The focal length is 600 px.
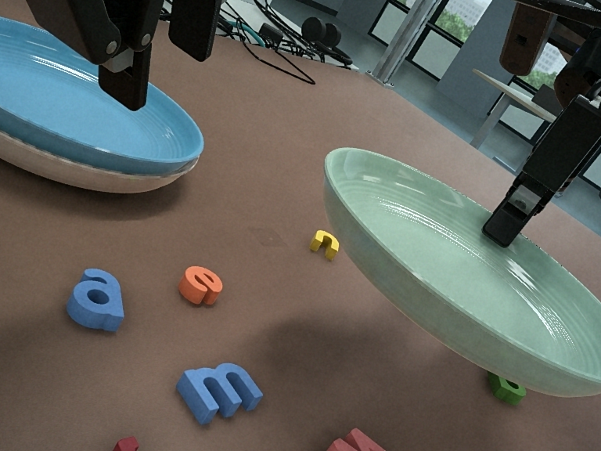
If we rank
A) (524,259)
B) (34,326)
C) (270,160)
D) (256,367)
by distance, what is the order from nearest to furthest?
(34,326) < (256,367) < (524,259) < (270,160)

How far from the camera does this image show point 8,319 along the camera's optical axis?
0.925ft

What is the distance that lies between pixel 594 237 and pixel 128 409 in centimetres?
120.3

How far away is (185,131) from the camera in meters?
0.500

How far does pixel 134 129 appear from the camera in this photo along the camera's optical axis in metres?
0.490

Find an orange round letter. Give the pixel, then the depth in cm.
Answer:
[210, 283], 36.8 cm

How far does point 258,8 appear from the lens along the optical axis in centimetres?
149.3

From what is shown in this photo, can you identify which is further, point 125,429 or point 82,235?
point 82,235

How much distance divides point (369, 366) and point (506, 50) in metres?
0.282

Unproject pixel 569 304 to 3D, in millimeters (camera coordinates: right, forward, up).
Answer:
(170, 378, -50)

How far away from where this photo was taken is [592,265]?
1.019 m

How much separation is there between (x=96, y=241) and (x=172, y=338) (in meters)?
0.083

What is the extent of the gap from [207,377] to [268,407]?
4.2cm

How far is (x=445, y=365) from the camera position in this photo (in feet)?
1.509

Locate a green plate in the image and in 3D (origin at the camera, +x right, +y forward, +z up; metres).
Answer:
(394, 215), at (0.061, 0.387, 0.006)

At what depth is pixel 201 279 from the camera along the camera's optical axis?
0.367 meters

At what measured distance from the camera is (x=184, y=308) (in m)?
0.355

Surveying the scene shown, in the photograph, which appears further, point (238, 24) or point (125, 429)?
point (238, 24)

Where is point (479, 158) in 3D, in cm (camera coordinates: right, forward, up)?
(39.9, 133.2, 14.9)
